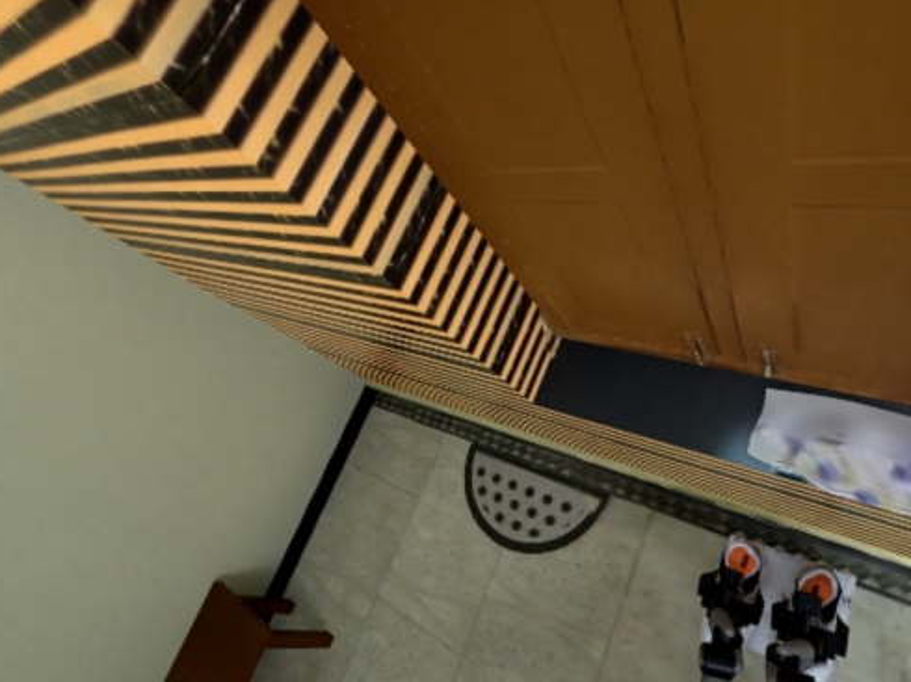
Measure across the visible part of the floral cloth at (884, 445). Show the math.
Real size ≈ 18.8 cm
Opposite edges: (873, 505), (892, 411)
Size in the image = √((892 - 873)² + (505 - 411)²) = 96 px
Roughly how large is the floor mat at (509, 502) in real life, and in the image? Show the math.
Real size ≈ 54.0 cm
Opposite edges: (464, 486), (586, 531)
Size in the image = √((586 - 464)² + (531 - 486)²) = 130 px
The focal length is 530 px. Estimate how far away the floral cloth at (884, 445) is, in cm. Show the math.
Distance from the camera = focal length · real size / size in the image = 530 · 18.8 / 96 = 103.8 cm
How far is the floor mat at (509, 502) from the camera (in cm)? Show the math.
Distance from the camera = focal length · real size / size in the image = 530 · 54.0 / 130 = 220.2 cm
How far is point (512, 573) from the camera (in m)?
2.00
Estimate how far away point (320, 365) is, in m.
2.46
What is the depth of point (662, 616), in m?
1.69
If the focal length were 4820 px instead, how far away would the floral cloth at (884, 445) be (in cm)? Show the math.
Distance from the camera = focal length · real size / size in the image = 4820 · 18.8 / 96 = 943.9 cm
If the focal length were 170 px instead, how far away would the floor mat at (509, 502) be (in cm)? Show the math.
Distance from the camera = focal length · real size / size in the image = 170 · 54.0 / 130 = 70.6 cm
